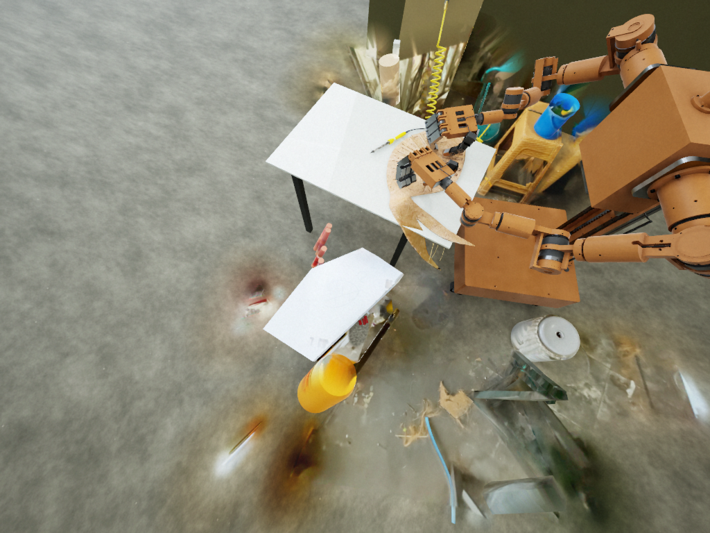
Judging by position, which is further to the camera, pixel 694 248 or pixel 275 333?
pixel 275 333

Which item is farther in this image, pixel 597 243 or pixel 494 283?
pixel 494 283

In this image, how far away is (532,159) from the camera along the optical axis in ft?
6.416

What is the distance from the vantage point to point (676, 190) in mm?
727

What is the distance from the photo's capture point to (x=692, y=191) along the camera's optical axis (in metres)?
0.702

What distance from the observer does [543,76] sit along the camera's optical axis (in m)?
1.222

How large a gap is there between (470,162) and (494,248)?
1.728 ft

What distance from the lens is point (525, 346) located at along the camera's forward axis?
1.551 meters

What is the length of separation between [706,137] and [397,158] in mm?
917

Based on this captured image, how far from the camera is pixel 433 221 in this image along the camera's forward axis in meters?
1.150

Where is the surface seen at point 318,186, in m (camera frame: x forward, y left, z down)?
(1.200, 0.161, -0.353)

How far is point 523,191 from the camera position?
6.344 feet

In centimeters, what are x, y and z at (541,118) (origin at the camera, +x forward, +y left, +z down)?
(156.7, -107.7, -85.3)

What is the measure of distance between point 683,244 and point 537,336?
91.8cm

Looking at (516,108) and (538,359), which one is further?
(538,359)

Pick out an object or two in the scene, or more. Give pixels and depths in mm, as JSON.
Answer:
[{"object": "blue container", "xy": [561, 103], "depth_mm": 1459}, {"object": "white tapered cylinder", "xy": [549, 337], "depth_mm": 1443}, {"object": "white rectangular block", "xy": [330, 294], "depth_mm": 1136}, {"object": "yellow stool", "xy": [532, 146], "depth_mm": 1658}]

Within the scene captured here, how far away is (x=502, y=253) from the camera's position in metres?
1.532

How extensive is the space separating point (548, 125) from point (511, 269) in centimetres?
85.6
